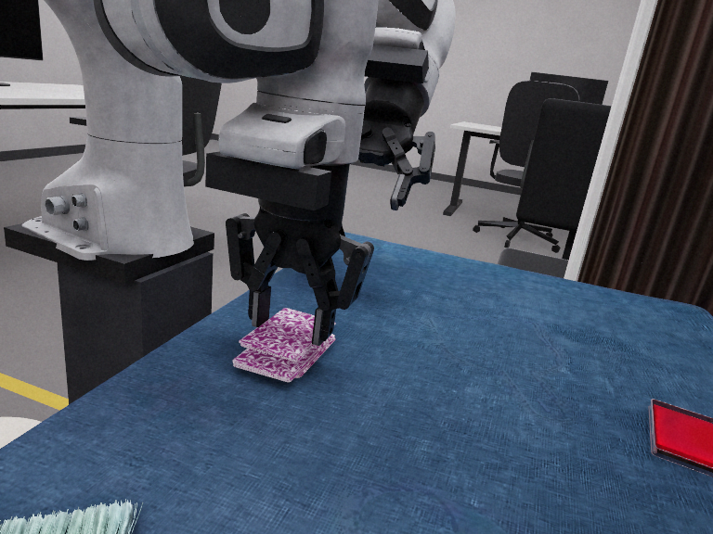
<question>Does the camera see the red flat case at (681, 437) at a greater distance than point (446, 25)? Write 1 for yes and 0 for no.</question>
<answer>0</answer>
<question>please estimate depth for the pink cards at (294, 342)</question>
<answer>47cm</answer>
<question>Tell me if point (373, 496) is farther away than point (550, 139). Write 1 for yes and 0 for no.</question>
<answer>0</answer>
<question>What's the depth of point (629, 514) in this frame?</question>
<answer>36cm</answer>
<question>What is the depth value of point (178, 339)?</question>
<answer>50cm</answer>
<question>I need the actual distance from the pink cards at (294, 342) to point (474, 468), not the on-screen one.</question>
<answer>19cm</answer>
